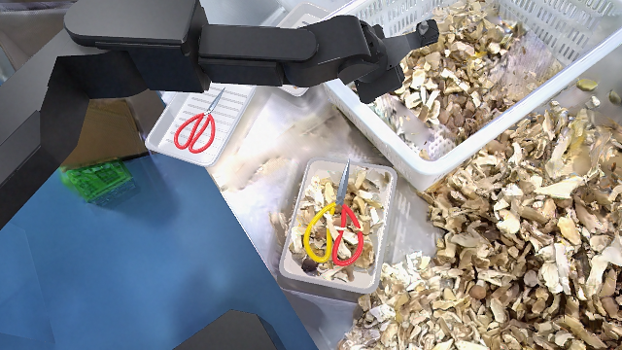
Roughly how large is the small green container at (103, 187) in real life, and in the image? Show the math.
Actual size ≈ 21.7 cm
Edge pixels: (78, 192), (125, 165)
Apparent size = √((125 − 78)² + (192 − 165)²) = 54 px
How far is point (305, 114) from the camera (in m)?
1.024
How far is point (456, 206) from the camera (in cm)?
84.8
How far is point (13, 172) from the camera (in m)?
0.496
